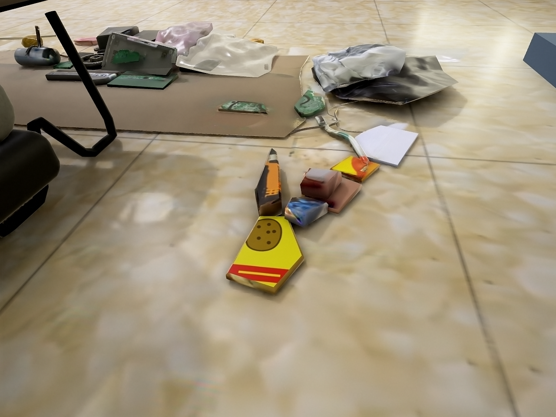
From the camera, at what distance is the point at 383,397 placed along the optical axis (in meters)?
0.28

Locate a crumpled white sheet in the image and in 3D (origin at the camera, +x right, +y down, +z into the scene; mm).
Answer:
[374, 63], at (201, -302, 702)

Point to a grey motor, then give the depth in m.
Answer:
[32,56], 0.927 m

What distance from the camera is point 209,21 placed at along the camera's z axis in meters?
1.38

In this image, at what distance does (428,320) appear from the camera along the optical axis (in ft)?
1.10

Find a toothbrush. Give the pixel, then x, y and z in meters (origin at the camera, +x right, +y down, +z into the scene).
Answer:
[339,134], at (0.111, -0.133, 0.606)

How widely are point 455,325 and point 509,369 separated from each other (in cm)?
5.3

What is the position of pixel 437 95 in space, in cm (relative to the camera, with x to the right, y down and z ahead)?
(35.8, -25.3, 75.6)

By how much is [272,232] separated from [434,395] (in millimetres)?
230

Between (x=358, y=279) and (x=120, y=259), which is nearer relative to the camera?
(x=358, y=279)

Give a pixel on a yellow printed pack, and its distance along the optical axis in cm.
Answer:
[267,240], 40.4 cm

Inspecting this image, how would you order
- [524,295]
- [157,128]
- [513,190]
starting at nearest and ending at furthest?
1. [524,295]
2. [513,190]
3. [157,128]

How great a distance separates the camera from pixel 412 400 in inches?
10.98

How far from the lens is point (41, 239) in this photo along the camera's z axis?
431 millimetres

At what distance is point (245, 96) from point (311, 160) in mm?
294

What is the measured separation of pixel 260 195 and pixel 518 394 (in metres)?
0.33

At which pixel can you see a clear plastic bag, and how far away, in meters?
(208, 60), 0.883 meters

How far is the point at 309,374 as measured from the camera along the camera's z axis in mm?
296

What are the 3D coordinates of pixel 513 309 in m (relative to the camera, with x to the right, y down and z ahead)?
(0.239, 0.102, 0.341)

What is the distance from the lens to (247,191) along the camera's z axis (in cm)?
49.9

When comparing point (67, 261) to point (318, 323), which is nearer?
point (318, 323)

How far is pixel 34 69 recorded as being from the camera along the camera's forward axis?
0.94 metres
